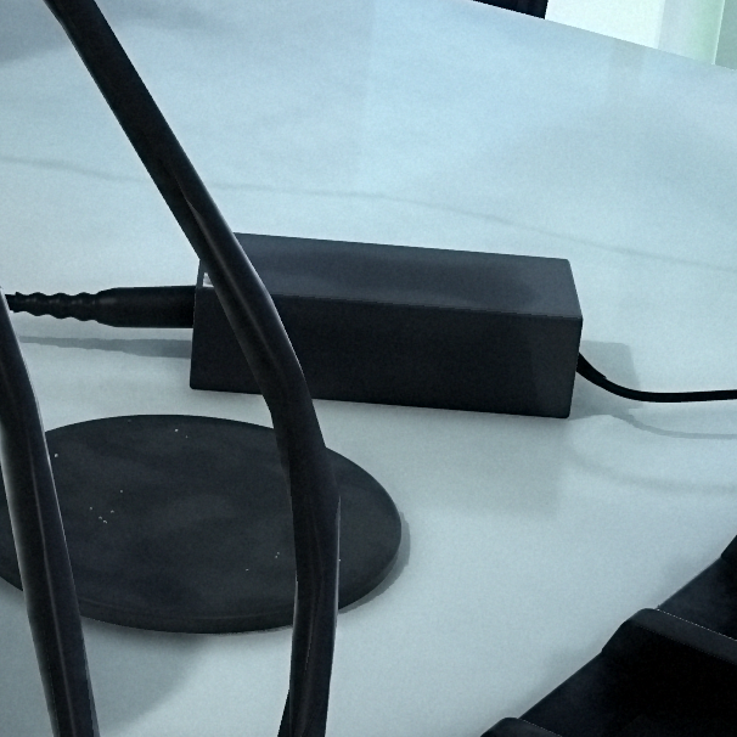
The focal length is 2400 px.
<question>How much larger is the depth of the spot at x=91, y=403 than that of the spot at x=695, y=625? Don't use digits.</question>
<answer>one hundred forty-eight millimetres</answer>
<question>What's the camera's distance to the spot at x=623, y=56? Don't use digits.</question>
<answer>one thousand fifty-five millimetres</answer>
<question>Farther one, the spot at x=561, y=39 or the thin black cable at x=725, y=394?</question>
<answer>the spot at x=561, y=39</answer>
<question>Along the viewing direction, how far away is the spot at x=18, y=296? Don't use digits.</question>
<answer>seven hundred six millimetres</answer>
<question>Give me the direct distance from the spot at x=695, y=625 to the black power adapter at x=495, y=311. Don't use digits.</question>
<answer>one hundred seventy-four millimetres</answer>
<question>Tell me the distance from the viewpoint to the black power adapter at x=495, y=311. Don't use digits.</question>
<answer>six hundred eighty-nine millimetres</answer>
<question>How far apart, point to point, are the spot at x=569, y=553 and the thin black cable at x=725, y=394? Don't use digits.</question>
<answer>ninety-one millimetres</answer>
